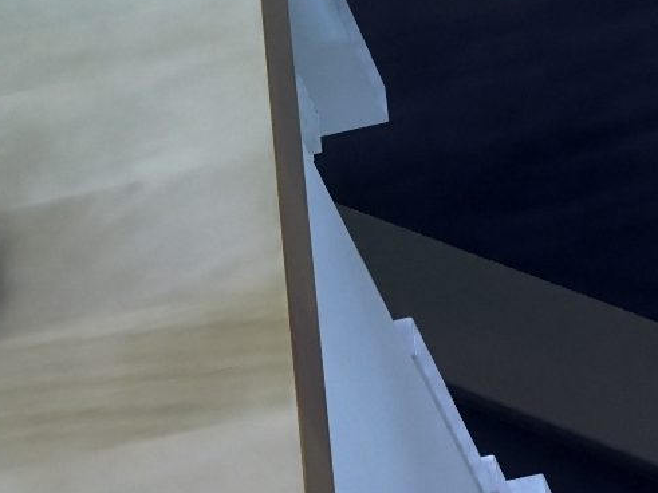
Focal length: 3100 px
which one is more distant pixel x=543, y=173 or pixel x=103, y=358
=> pixel x=543, y=173
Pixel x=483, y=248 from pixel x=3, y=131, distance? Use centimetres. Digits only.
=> 100
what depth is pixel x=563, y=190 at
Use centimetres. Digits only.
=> 191
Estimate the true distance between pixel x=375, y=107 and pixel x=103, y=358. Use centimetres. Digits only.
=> 44
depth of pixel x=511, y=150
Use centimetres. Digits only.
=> 194
